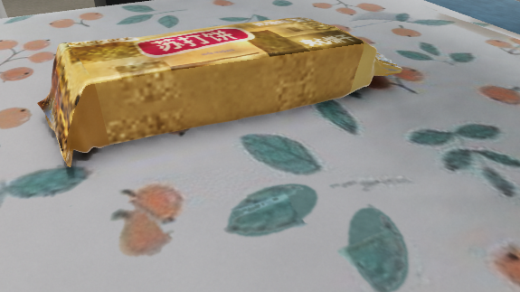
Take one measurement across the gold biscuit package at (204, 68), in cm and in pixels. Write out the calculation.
Actual span ≈ 18.3 cm
Edges: (42, 110), (348, 32)
Span in the image = √((348 - 42)² + (110 - 32)²) = 316 px
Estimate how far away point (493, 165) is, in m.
0.18
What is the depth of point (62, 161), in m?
0.18
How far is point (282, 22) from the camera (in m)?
0.23
